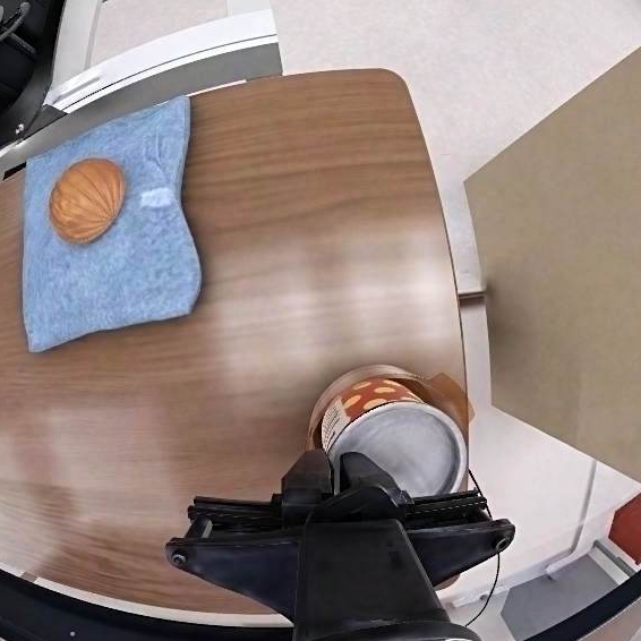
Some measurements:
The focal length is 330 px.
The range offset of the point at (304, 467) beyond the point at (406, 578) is 60 millimeters.
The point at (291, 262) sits 185 millimeters from the camera.
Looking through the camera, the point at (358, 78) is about 180 millimeters away.
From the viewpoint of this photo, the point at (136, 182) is 164 millimeters away.
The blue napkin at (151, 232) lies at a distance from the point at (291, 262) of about 83 millimeters.
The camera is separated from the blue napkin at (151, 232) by 166 millimeters.
